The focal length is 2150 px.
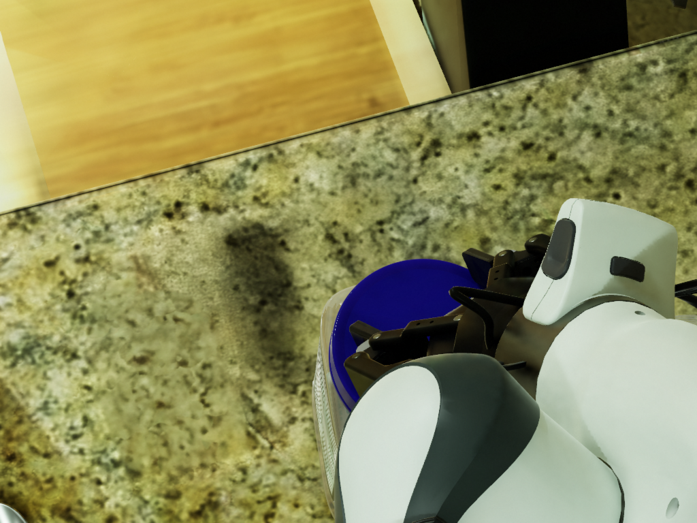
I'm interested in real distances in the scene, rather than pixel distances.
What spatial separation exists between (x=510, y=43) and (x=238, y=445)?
37.6 cm

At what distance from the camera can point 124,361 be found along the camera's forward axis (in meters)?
1.439

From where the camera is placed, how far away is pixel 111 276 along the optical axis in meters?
1.465

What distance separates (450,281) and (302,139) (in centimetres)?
26.8

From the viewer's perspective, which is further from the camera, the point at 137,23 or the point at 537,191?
the point at 137,23

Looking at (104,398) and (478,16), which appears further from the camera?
(478,16)

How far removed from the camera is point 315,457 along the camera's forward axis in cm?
141.9

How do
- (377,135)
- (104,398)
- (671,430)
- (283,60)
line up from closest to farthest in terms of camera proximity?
1. (671,430)
2. (104,398)
3. (377,135)
4. (283,60)

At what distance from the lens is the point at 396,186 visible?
150.7 cm

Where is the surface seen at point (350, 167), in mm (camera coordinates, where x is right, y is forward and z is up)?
(2, 1511, 66)

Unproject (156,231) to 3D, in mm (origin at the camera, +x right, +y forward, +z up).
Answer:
(-133, 1481, 20)

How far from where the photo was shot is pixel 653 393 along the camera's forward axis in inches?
38.62

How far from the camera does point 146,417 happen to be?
142.3cm

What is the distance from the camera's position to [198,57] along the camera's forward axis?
164.3 centimetres

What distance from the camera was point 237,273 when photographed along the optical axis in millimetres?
1471

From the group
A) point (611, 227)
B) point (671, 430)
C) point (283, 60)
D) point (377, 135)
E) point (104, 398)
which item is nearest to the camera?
point (671, 430)

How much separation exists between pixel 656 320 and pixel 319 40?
67.6 centimetres

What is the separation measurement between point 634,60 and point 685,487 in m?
0.654

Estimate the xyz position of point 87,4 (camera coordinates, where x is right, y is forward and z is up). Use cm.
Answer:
(-20.1, 165.7, 19.8)

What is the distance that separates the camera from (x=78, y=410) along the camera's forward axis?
4.667 feet

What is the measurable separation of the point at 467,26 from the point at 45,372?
0.400 meters

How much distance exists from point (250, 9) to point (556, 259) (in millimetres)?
631

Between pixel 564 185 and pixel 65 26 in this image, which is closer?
pixel 564 185
